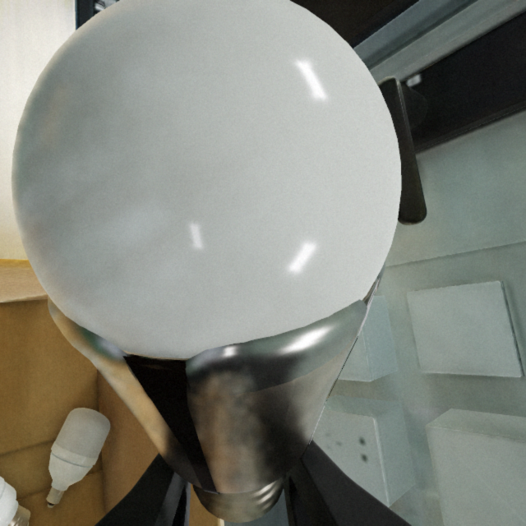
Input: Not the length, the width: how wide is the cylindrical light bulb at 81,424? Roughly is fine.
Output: Maybe 5cm.
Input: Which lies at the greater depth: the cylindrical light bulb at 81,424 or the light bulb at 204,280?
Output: My answer is the cylindrical light bulb.
